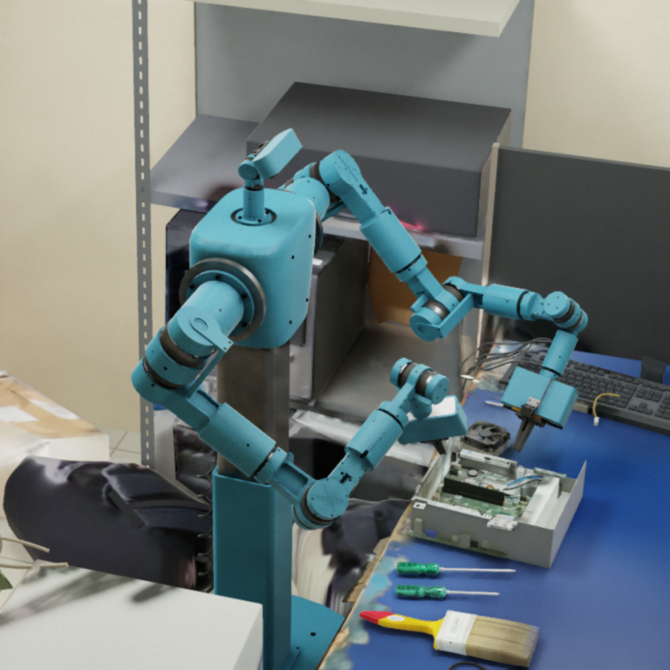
the paintbrush at <483, 632> distance to camera (m) ... 3.2
the spot at pixel <326, 100> distance to camera (m) ... 4.4
the green handled screwdriver at <406, 570> distance to camera (m) ... 3.4
the open grey computer case at <475, 523> distance to camera (m) ... 3.5
the spot at pixel <557, 57> distance to camera (m) ... 4.4
the spot at pixel <135, 489> distance to camera (m) ... 4.6
sensor-to-spot at pixel <184, 352> distance (m) ... 3.1
which farther the spot at pixel <264, 576> vs the spot at pixel <104, 497> ... spot at pixel <104, 497>
